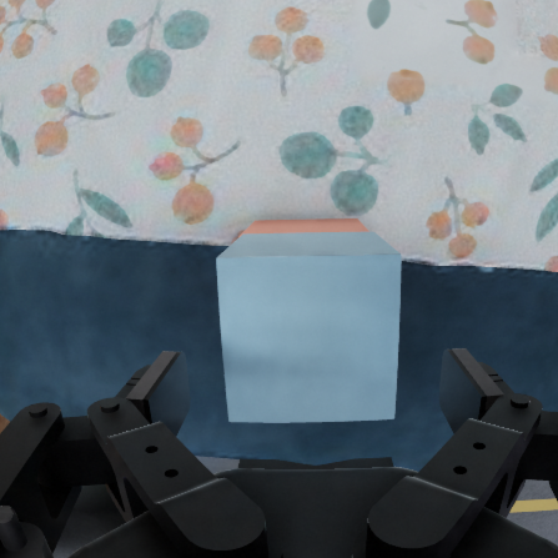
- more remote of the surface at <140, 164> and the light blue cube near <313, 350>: the surface at <140, 164>
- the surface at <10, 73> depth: 29.1 cm
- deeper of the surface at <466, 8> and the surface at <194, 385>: the surface at <194, 385>
